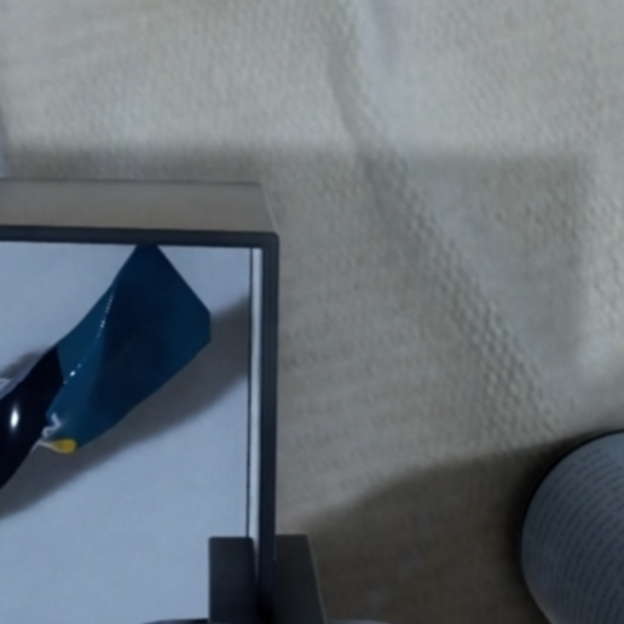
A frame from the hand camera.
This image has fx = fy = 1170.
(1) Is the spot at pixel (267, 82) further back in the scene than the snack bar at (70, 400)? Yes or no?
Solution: yes
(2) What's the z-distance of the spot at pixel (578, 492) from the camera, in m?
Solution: approximately 0.252 m
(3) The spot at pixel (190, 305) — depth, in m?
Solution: approximately 0.194 m
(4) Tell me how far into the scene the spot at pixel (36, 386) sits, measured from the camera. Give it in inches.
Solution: approximately 7.2 in
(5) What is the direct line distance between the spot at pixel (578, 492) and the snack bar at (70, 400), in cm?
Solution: approximately 11.8 cm
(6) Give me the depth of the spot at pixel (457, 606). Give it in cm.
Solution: approximately 27.7 cm
